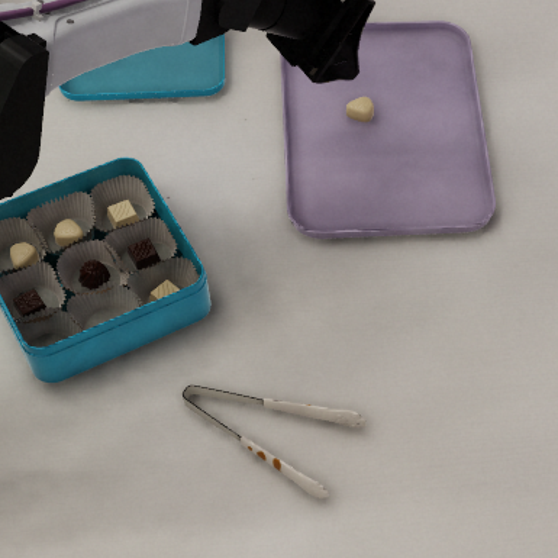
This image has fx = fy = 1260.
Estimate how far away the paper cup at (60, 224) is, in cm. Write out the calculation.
Actual size ≈ 6.3 cm
Opposite edges: (36, 236), (94, 208)
Size in the image = sqrt((94 - 36)^2 + (236 - 208)^2) = 64 px
Distance = focal length * actual size / size in the image = 1260 * 6.3 / 64 = 124.0 cm
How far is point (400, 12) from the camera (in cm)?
151.4
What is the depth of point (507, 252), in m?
1.328
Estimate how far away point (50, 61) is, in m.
0.938
